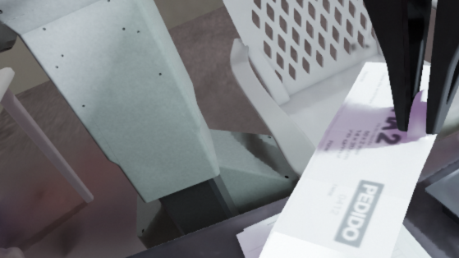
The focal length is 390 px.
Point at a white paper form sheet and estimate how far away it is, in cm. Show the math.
Pixel: (340, 217)
Endpoints: (303, 173), (400, 226)
Size in pixels = √((400 − 303)² + (226 − 173)²) = 111 px
True size ≈ 5.1 cm
Depth = focal length × true size / size in pixels = 390 × 5.1 / 111 = 17.9 cm
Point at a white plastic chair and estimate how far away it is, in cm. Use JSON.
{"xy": [286, 116], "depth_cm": 96.5}
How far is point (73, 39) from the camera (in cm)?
57.6
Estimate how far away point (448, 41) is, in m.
0.166
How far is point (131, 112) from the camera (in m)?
0.660
